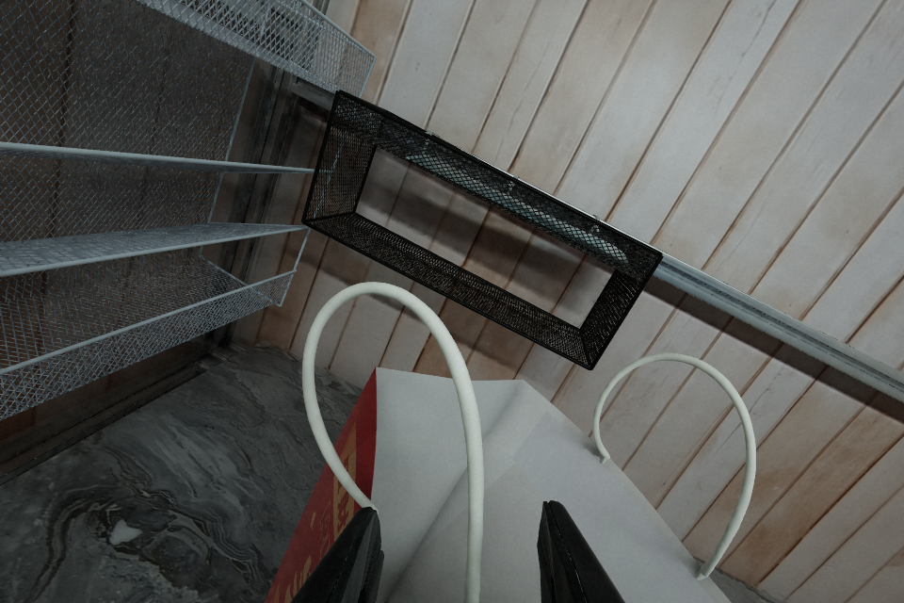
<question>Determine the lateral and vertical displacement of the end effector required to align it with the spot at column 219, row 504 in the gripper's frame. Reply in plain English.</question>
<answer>Aligning the claw with the spot at column 219, row 504 in the gripper's frame takes 24.1 cm left and 24.4 cm down.</answer>
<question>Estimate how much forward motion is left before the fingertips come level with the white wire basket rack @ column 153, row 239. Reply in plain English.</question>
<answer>The forward offset of the white wire basket rack @ column 153, row 239 from the gripper's fingertips along the approach axis is 24.7 cm.</answer>
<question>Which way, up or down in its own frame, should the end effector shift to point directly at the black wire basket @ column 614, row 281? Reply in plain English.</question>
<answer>For pointing at the black wire basket @ column 614, row 281, the required vertical shift in the gripper frame is down.</answer>
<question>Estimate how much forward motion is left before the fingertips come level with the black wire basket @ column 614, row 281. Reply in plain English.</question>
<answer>The forward offset of the black wire basket @ column 614, row 281 from the gripper's fingertips along the approach axis is 35.7 cm.</answer>
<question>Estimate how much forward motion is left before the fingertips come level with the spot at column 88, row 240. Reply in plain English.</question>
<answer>The forward offset of the spot at column 88, row 240 from the gripper's fingertips along the approach axis is 23.4 cm.</answer>
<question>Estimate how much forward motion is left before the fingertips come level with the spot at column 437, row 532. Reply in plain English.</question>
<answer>The forward offset of the spot at column 437, row 532 from the gripper's fingertips along the approach axis is 14.8 cm.</answer>
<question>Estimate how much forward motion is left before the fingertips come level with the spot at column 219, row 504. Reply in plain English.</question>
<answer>The forward offset of the spot at column 219, row 504 from the gripper's fingertips along the approach axis is 20.2 cm.</answer>
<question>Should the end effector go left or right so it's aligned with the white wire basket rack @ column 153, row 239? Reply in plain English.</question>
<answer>Measured against the claw, the white wire basket rack @ column 153, row 239 lies left.</answer>
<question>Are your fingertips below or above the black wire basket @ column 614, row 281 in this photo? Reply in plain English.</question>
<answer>The fingertips appear below the black wire basket @ column 614, row 281 in the photo.</answer>
